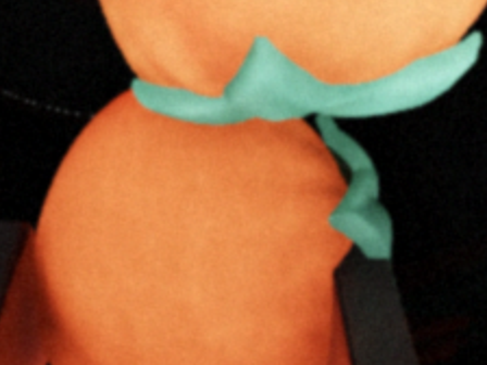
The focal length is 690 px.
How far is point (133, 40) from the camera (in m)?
0.07
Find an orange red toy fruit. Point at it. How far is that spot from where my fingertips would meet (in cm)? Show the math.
Where the fingertips would meet: pixel (181, 274), depth ≈ 9.7 cm
Orange red toy fruit: pixel (151, 279), depth ≈ 7.7 cm
Forward = object depth - fingertip depth = 7.7 - 9.7 = -2.0 cm
Right of the fingertips ≈ -0.2 cm
Down from the fingertips ≈ -0.1 cm
Distance = sqrt(forward^2 + right^2 + down^2) = sqrt((-2.0)^2 + (-0.2)^2 + (-0.1)^2) = 2.0 cm
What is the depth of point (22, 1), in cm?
12.4
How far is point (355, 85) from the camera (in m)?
0.07
